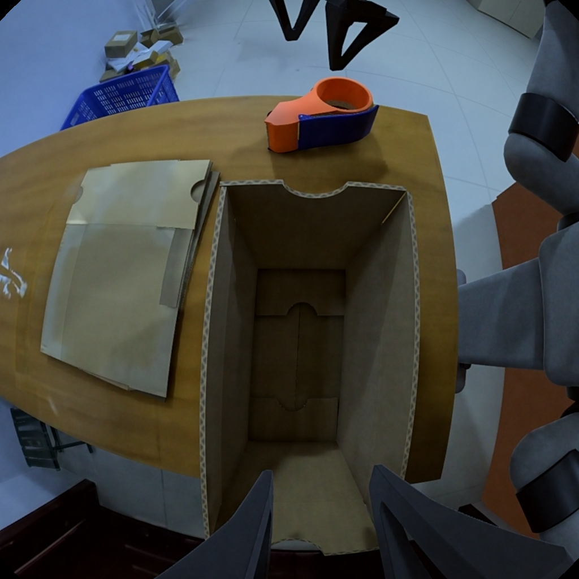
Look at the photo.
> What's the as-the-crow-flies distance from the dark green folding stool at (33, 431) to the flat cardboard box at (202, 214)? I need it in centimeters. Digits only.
128.7
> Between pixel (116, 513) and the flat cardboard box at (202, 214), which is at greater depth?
pixel (116, 513)
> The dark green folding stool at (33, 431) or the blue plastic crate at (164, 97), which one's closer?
dark green folding stool
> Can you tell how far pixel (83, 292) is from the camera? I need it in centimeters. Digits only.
28.8
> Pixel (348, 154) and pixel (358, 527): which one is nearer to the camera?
pixel (358, 527)
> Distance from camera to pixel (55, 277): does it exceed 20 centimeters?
yes
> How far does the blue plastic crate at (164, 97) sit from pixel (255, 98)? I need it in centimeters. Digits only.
109.4
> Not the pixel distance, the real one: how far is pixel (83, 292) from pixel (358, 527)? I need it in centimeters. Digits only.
38.3
